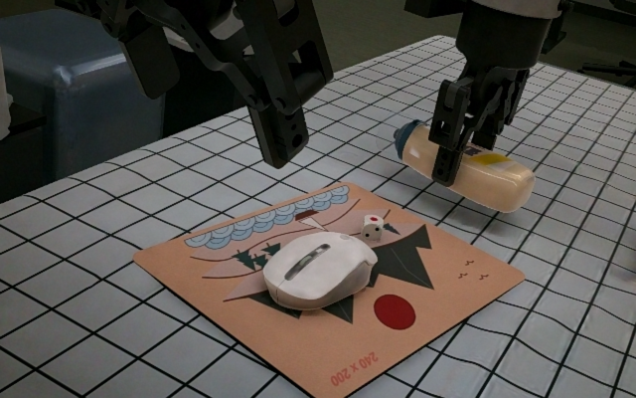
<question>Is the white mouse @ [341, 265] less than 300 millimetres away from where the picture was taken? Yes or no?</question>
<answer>No</answer>
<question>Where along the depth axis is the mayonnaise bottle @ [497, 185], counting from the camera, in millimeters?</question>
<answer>689</answer>
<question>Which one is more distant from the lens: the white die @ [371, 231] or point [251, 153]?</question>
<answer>point [251, 153]</answer>
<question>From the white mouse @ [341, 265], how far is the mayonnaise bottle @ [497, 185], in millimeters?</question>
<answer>206</answer>
